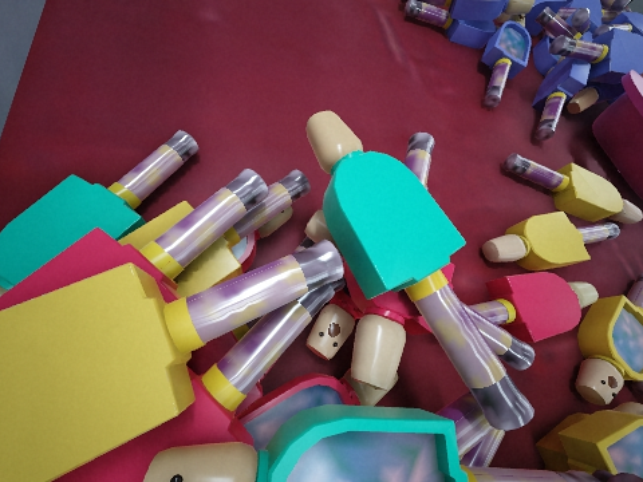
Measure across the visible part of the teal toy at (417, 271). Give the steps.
Physical size ≈ 18.4 cm
Endpoints: (306, 125), (530, 419)
Apparent size = √((530 − 306)² + (419 − 125)²) = 370 px
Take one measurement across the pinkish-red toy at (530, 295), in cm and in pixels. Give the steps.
Physical size ≈ 7.7 cm
Endpoints: (502, 277), (575, 326)
Apparent size = √((575 − 502)² + (326 − 277)²) = 88 px
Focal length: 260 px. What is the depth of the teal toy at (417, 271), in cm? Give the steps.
Distance from the camera = focal length × physical size / apparent size = 260 × 18.4 / 370 = 12.9 cm
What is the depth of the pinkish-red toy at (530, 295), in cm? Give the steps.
Distance from the camera = focal length × physical size / apparent size = 260 × 7.7 / 88 = 22.8 cm
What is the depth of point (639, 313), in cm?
26.4
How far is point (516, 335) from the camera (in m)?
0.237
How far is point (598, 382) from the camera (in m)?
0.227
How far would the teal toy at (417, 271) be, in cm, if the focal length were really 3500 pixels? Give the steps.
Distance from the camera = focal length × physical size / apparent size = 3500 × 18.4 / 370 = 174.1 cm
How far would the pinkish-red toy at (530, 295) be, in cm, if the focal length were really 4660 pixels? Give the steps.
Distance from the camera = focal length × physical size / apparent size = 4660 × 7.7 / 88 = 407.8 cm
